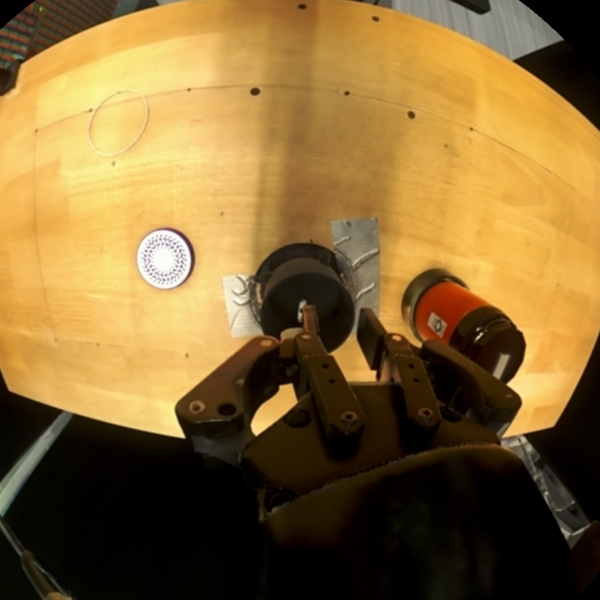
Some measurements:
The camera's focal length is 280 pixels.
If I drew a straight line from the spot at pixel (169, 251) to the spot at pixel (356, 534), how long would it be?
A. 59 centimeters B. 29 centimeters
B
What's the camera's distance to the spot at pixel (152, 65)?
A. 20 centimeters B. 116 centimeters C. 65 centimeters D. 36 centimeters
A
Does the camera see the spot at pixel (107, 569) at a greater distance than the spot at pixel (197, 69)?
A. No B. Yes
B
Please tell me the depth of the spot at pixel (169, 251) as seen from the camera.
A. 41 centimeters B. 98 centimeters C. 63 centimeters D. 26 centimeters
D
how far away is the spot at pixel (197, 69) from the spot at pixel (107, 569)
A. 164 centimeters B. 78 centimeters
B
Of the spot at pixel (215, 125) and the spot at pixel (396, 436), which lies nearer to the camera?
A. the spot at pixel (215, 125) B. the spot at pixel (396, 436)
B
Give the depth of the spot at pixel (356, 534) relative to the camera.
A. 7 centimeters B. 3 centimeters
B
